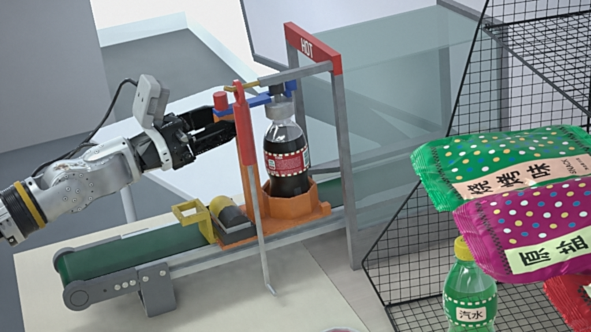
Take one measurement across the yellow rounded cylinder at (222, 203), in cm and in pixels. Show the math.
Physical span: about 3.3 cm
Endpoints: (211, 214), (229, 198)
Apparent span = sqrt((229 - 211)^2 + (214 - 198)^2) = 24 px
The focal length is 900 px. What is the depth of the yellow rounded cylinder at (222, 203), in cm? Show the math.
Depth = focal length * physical span / apparent span = 900 * 3.3 / 24 = 123.8 cm
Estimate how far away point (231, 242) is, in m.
1.174
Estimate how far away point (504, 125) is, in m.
1.233
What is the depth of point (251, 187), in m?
1.128
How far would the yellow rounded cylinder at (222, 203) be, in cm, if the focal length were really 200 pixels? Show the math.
Depth = focal length * physical span / apparent span = 200 * 3.3 / 24 = 27.5 cm
